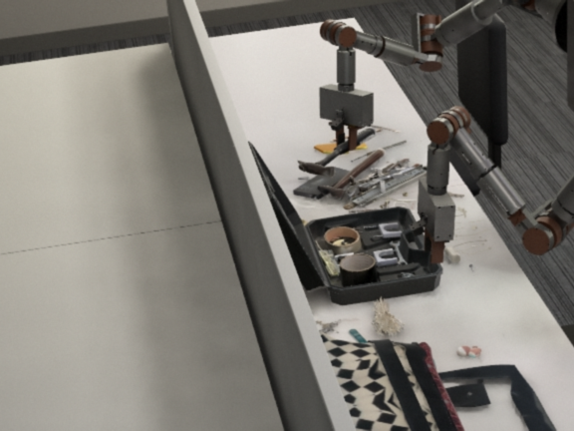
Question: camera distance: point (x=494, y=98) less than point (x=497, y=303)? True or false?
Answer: False

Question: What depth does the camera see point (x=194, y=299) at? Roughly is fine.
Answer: 349 cm

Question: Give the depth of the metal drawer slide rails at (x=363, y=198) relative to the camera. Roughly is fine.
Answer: 388 cm

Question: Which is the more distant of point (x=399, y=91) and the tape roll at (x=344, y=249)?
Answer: Point (x=399, y=91)

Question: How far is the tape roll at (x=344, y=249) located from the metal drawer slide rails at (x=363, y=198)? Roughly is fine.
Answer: 30 cm

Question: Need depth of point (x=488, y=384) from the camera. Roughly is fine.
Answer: 308 cm

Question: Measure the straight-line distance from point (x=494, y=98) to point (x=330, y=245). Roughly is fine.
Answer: 110 cm

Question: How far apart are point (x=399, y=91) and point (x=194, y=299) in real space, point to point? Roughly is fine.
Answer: 131 cm

